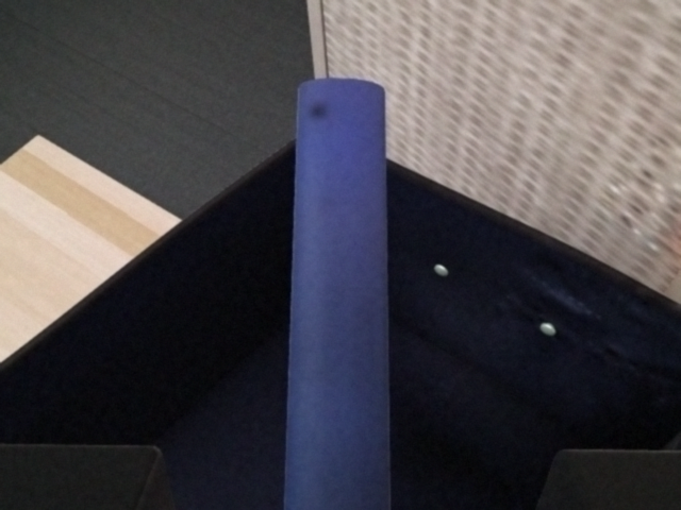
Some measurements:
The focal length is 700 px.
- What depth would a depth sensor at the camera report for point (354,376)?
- 13.1 centimetres
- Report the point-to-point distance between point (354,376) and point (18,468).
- 8.9 centimetres
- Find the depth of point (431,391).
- 54.2 centimetres
